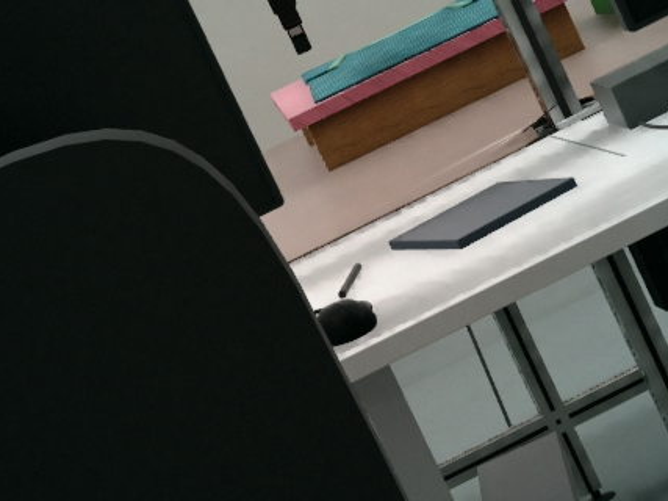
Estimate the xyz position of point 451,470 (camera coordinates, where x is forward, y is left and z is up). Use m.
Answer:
(4.778, -0.189, -0.355)

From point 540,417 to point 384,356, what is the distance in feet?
6.512

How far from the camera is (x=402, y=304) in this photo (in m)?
2.957

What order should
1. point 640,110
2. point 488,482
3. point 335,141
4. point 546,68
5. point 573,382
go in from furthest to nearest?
point 573,382 → point 335,141 → point 546,68 → point 640,110 → point 488,482

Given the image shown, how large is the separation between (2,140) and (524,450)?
826mm

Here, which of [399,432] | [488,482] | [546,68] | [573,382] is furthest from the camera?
[573,382]

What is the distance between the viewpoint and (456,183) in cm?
354.6

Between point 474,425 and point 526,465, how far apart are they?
11.169ft

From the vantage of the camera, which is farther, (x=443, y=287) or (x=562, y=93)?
(x=562, y=93)

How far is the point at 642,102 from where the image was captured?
333.3cm

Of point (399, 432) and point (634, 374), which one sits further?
point (634, 374)

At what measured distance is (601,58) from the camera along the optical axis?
3973mm

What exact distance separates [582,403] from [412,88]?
2.862 feet

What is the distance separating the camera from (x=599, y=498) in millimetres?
4814

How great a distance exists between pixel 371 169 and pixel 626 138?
72.2cm

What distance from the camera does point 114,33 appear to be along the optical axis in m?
2.989

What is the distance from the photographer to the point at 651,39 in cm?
392.5

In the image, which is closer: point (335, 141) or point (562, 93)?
point (562, 93)

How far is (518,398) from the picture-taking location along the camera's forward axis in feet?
18.919

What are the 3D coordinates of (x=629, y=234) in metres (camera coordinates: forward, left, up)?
(2.856, -0.285, 0.016)

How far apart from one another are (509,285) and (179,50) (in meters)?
0.431

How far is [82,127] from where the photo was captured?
299.3 cm

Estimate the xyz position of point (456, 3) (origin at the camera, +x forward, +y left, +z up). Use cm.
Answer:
(446.7, -18.4, 37.2)
